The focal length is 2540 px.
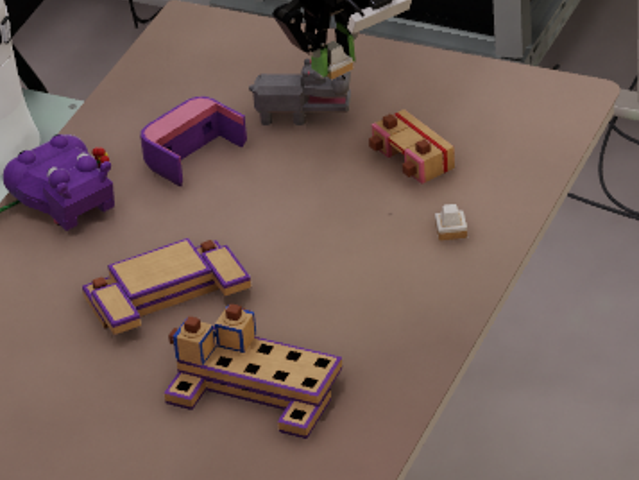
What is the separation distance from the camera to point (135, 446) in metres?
2.573

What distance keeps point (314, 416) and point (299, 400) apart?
0.024m

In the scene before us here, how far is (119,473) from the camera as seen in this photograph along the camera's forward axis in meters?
2.544

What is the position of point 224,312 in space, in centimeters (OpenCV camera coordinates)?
(-9.8, 7.5, 262.2)

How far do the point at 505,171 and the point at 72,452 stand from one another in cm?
63.2

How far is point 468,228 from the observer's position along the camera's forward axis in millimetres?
2815

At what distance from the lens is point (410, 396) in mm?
2605

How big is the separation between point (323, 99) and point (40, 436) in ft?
1.966

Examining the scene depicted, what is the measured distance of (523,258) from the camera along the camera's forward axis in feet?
9.078

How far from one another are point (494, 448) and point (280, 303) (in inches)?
44.33

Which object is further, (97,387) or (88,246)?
(88,246)

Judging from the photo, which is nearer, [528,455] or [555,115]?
[555,115]

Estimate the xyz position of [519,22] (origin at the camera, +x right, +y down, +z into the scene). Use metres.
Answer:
(0.337, -0.366, 4.272)

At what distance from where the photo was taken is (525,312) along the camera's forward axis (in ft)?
13.220

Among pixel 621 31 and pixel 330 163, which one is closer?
pixel 330 163

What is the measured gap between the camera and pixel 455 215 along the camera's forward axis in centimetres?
278.8

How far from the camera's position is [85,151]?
2900mm

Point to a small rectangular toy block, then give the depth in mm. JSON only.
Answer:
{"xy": [124, 316], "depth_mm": 2684}
